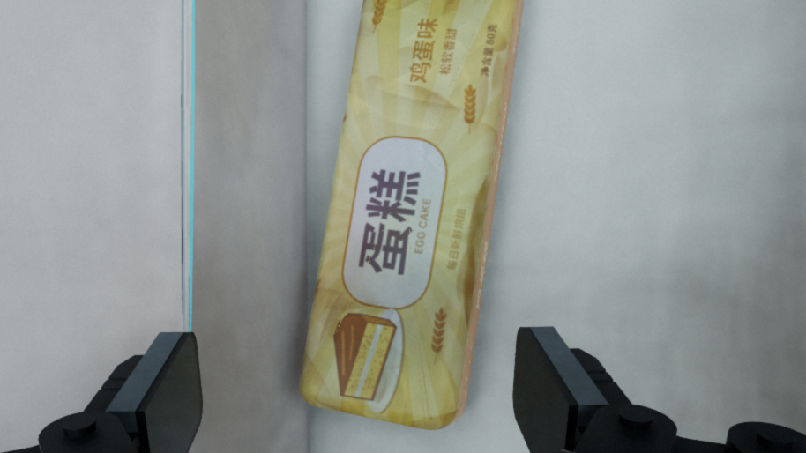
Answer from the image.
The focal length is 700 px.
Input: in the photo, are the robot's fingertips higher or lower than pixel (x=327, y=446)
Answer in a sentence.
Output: In the photo, the robot's fingertips appear higher than pixel (x=327, y=446).
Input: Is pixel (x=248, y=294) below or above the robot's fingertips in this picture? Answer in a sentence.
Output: In the picture, pixel (x=248, y=294) is above the robot's fingertips.
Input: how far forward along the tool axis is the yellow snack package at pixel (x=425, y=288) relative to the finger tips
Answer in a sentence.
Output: In the pointing direction, the distance still to close between the jaws and the yellow snack package is 0.099m.
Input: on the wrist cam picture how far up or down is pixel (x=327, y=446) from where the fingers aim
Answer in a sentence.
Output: Viewed through the wrist-mounted camera, pixel (x=327, y=446) is displaced vertically from the gripper's boresight by 0.093m down.
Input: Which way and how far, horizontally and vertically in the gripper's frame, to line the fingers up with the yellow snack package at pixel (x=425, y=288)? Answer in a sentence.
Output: To center the yellow snack package at pixel (x=425, y=288) on the tool axis, the gripper moves 0.025m to the right and 0.016m down.
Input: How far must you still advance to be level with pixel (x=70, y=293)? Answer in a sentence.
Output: The forward offset of pixel (x=70, y=293) from the gripper's fingertips along the gripper's pointing direction is 0.038m.
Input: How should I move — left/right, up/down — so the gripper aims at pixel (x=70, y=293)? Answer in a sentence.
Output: The gripper is lined up with pixel (x=70, y=293) once it moves 0.077m to the left and 0.004m up.
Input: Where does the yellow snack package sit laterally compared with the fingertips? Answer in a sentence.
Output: The sideways correction needed to align the end effector with the yellow snack package is 0.025m to the right.
